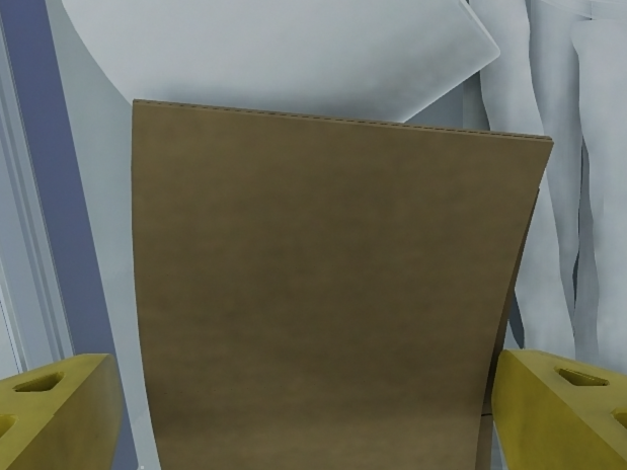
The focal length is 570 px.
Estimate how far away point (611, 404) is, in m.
0.072
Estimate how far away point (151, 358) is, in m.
0.090
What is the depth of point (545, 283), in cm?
11.6
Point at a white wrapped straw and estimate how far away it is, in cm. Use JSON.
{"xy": [617, 100], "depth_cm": 10.0}
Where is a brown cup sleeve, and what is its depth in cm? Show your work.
Location: (250, 310)
Endpoints: (137, 321), (492, 353)
Size in the image = sqrt((492 - 137)**2 + (353 - 321)**2) = 356 px
Physical size ~ 5.7 cm
Distance from the camera = focal length * physical size / size in the image = 570 * 5.7 / 356 = 9.1 cm
